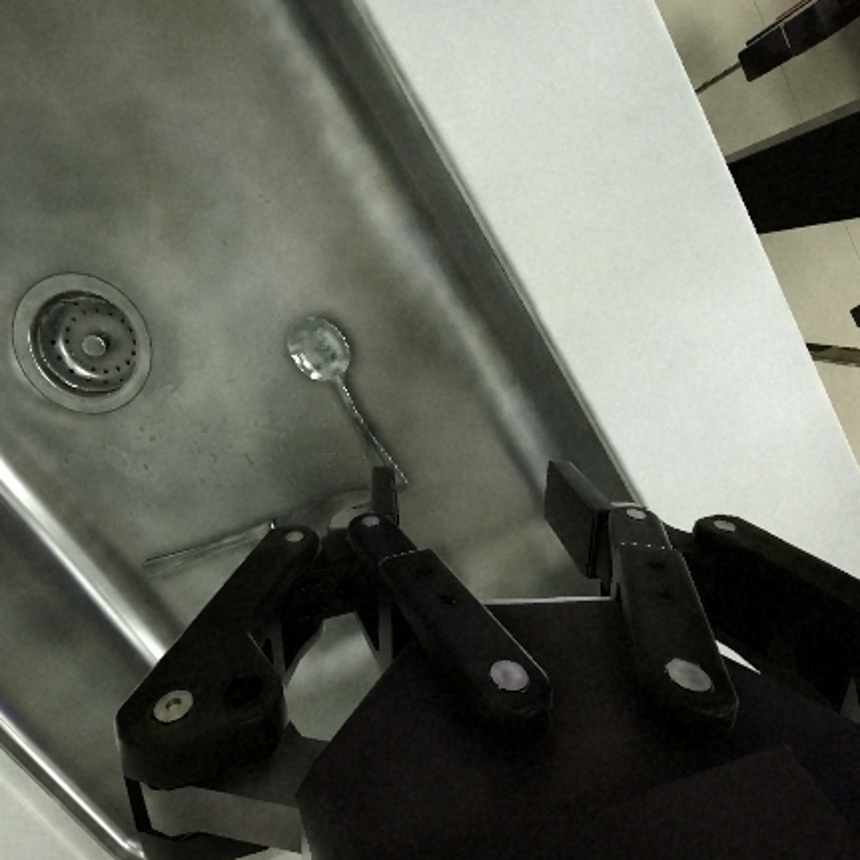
gap between jaw tips and the table knife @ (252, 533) in mm?
=> about 290 mm
how much distance between gripper fingers and the silver spoon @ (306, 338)
(in mm)
=> about 229 mm
what's the in-plane offset to the sink strainer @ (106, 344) from the tool tip's line
(in mm)
=> 265 mm to the left, 10 mm up
How far forward is the sink strainer, measured from the fingertips along where the gripper points in mm?
=> about 263 mm
What's the distance to point (342, 234) from the camera position in mm?
=> about 350 mm
aim check on point (358, 326), tolerance 40 mm
Answer yes or no.
=> no
